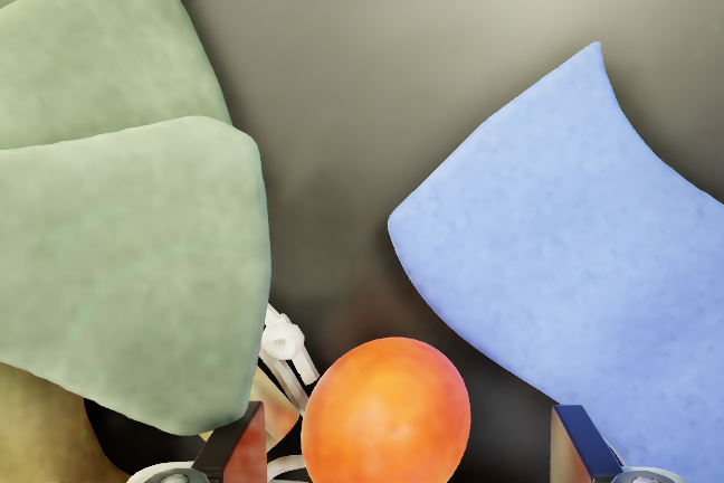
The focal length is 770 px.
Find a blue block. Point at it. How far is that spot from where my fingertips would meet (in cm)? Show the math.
Where the fingertips would meet: at (409, 426), depth ≈ 18.6 cm
Blue block: at (630, 318), depth ≈ 19.6 cm
Forward = object depth − fingertip depth = 19.6 − 18.6 = 1.0 cm
Right of the fingertips ≈ 5.6 cm
Down from the fingertips ≈ -2.5 cm
Total distance = √(forward² + right² + down²) = √(1.0² + 5.6² + (-2.5)²) = 6.2 cm
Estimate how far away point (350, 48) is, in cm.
20.2
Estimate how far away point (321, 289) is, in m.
0.21
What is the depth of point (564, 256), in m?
0.19
